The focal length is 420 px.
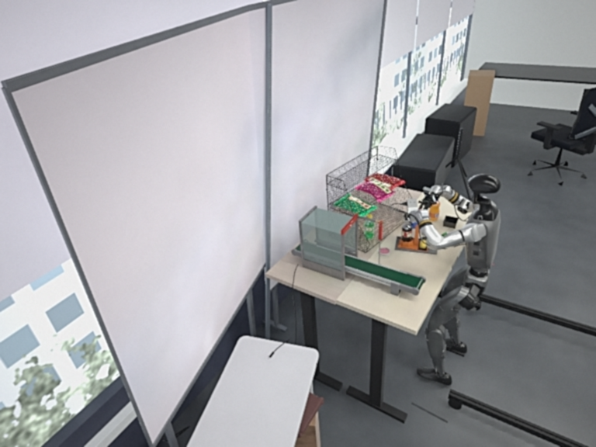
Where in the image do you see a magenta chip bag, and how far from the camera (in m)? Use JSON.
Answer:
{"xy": [381, 192], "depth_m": 2.386}

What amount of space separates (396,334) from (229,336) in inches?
43.98

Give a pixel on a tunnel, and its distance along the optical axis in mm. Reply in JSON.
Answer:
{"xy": [316, 238], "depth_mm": 2100}

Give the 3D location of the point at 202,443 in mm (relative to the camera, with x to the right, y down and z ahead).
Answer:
(-373, 857, 1632)

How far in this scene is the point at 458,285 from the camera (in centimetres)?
237.3

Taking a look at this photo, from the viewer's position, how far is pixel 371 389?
7.619 ft

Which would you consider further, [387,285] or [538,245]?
[538,245]

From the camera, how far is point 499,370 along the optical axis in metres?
2.539

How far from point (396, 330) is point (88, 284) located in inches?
87.40

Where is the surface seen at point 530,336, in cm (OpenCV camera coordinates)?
(151.8, 73.7, 273.6)

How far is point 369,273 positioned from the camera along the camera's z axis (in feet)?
6.777

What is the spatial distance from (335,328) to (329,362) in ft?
0.936

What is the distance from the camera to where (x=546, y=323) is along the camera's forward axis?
2.818 meters

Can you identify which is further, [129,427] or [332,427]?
[332,427]

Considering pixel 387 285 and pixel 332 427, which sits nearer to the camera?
pixel 387 285

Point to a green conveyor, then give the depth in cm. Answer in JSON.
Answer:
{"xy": [369, 268], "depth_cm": 209.7}

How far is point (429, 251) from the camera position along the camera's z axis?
7.526 feet

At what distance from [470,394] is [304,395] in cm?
119.2

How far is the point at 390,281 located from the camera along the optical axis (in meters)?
2.006

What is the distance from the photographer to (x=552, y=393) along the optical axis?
238.7 cm
